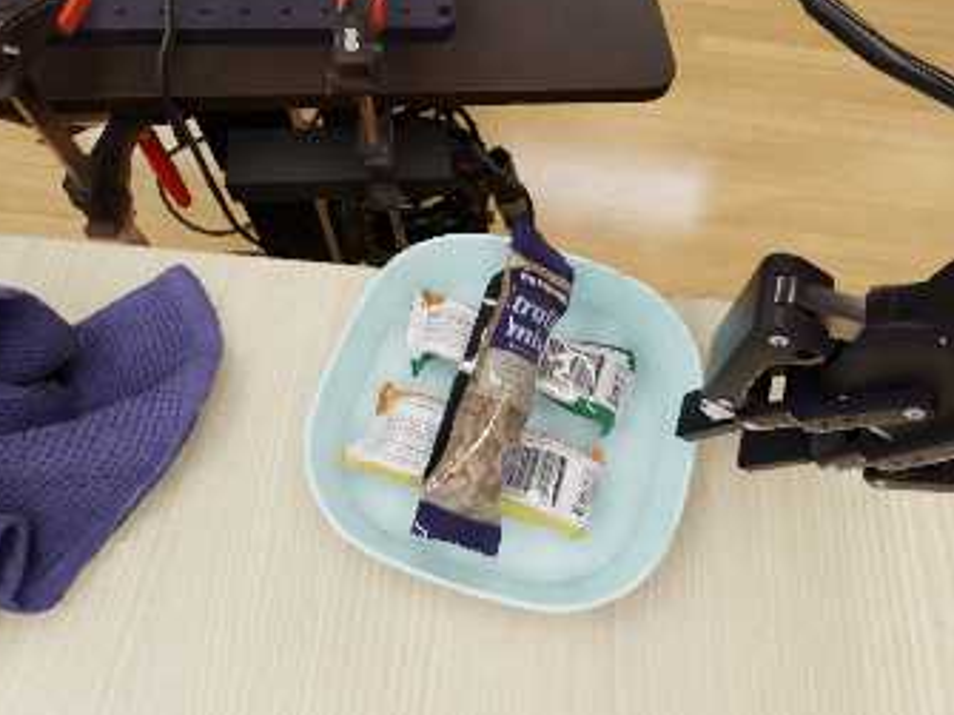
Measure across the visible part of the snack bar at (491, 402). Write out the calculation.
Physical size ~ 15.9 cm
Opposite edges: (451, 543), (540, 233)
Size in the image = sqrt((540 - 451)**2 + (543 - 233)**2) = 323 px
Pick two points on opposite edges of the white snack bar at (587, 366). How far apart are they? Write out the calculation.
Physical size ~ 4.1 cm
Opposite edges: (571, 412), (597, 342)
Size in the image = sqrt((597 - 571)**2 + (412 - 342)**2) = 75 px
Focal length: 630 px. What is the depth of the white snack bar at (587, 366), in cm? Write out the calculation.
Distance = focal length * physical size / size in the image = 630 * 4.1 / 75 = 34.4 cm
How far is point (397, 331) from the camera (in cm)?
35.1
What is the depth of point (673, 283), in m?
1.231
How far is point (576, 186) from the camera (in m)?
1.318
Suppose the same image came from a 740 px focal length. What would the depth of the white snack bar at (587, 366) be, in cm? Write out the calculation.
Distance = focal length * physical size / size in the image = 740 * 4.1 / 75 = 40.5 cm
